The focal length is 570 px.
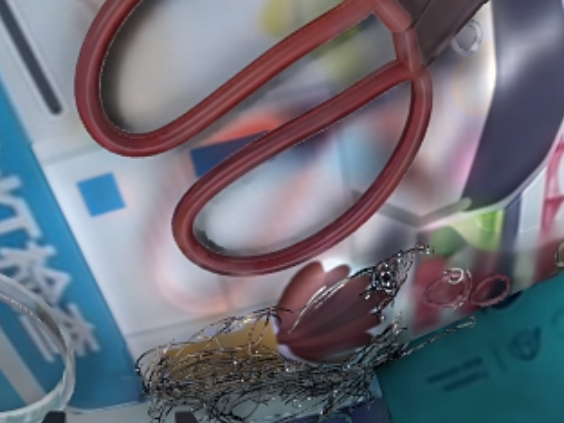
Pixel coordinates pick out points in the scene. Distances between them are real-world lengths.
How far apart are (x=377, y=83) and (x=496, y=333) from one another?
11.5cm

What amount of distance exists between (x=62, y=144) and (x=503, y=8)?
13.1cm

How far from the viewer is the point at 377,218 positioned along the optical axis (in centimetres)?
18.3

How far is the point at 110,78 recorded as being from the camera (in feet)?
0.452

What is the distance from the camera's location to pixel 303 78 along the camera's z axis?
0.151 meters

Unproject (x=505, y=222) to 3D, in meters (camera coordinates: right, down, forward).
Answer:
(0.081, 0.002, 0.197)

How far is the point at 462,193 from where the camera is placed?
0.607 ft

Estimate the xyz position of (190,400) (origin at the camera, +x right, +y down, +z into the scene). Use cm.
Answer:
(-3.5, 7.5, 21.5)

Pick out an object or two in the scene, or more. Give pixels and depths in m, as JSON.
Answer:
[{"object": "red handled scissors", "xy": [447, 0], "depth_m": 0.141}]

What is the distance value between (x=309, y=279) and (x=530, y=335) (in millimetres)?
92

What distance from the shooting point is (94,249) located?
16.6cm

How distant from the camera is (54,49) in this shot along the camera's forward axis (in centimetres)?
13.0

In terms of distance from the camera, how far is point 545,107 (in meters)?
0.174

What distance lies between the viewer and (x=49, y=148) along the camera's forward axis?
144mm

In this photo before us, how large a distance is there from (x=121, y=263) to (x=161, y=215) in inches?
0.86

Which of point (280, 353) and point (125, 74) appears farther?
point (280, 353)
